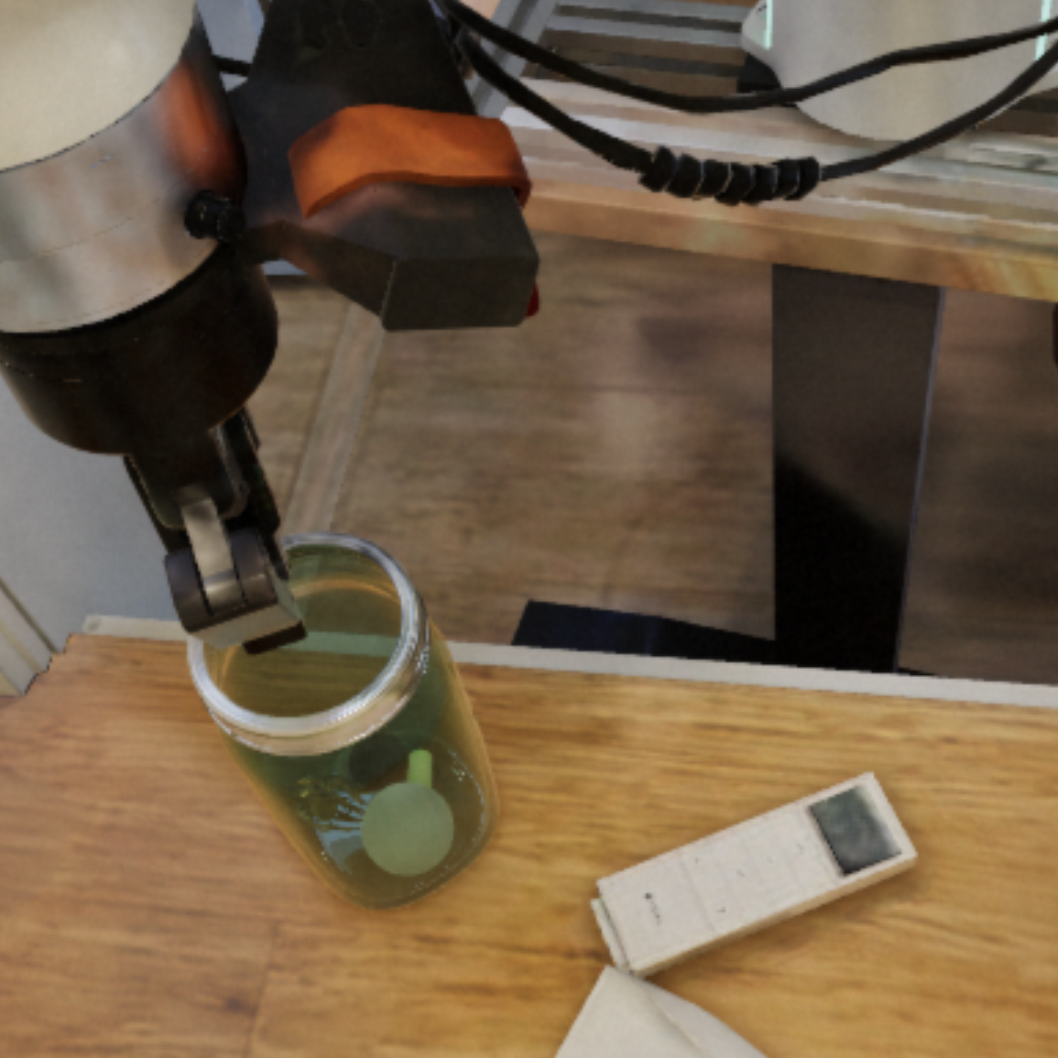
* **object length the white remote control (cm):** 13.4
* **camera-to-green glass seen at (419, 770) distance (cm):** 58.0
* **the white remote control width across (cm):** 4.4
